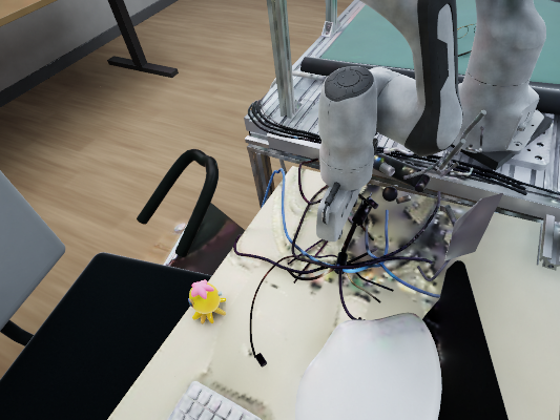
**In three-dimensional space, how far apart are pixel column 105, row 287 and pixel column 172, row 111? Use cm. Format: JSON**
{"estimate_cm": 160.9}

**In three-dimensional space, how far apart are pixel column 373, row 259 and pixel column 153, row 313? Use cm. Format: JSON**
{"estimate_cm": 58.8}

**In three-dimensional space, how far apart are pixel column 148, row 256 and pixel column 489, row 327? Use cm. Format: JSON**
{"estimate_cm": 140.6}

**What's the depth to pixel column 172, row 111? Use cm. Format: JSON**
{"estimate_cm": 242.7}

